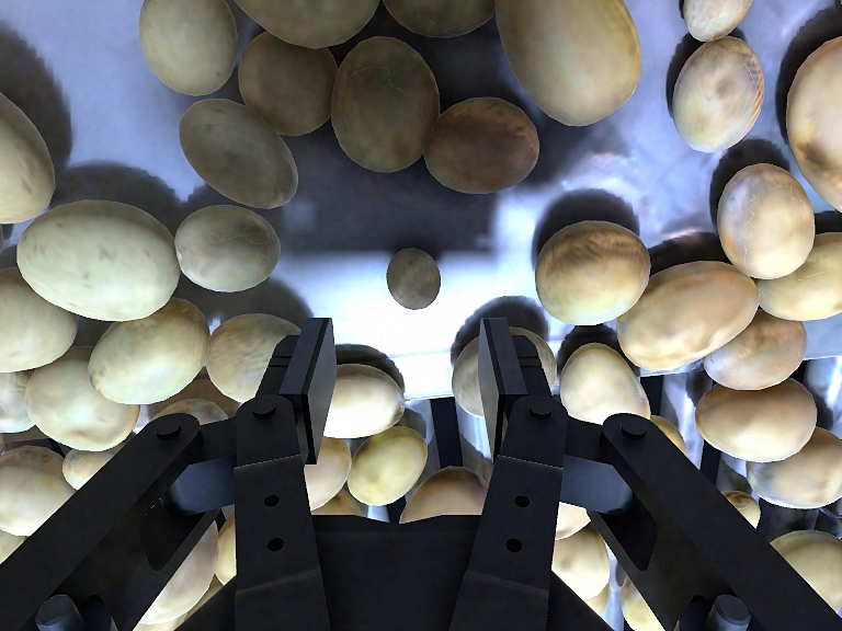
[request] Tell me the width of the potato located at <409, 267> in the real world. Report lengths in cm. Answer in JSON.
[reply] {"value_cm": 2.0}
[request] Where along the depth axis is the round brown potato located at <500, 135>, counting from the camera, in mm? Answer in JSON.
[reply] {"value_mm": 170}
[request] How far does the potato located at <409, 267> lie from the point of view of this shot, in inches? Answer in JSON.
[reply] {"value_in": 8.0}
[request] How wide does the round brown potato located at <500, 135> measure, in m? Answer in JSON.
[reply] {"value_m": 0.035}
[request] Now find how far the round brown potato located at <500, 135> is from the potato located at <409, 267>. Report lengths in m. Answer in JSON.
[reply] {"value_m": 0.056}
